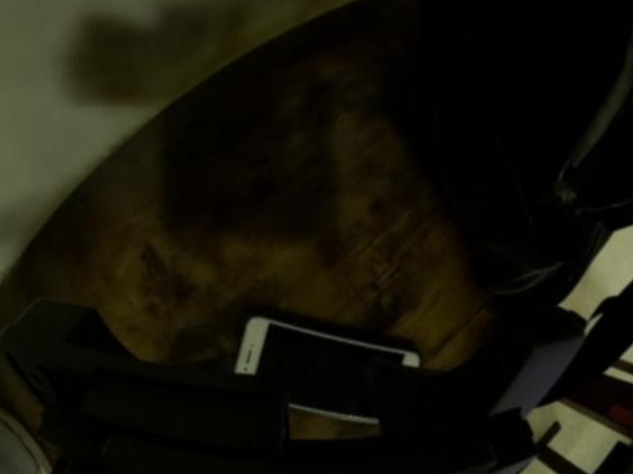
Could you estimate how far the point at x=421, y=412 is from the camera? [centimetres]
8.2
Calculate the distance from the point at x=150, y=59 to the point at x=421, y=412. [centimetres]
27.4
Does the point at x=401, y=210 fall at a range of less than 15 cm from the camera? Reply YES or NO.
NO.
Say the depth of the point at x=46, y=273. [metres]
0.196
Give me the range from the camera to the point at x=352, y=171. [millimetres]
221
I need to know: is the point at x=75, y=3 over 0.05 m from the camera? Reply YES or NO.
YES.
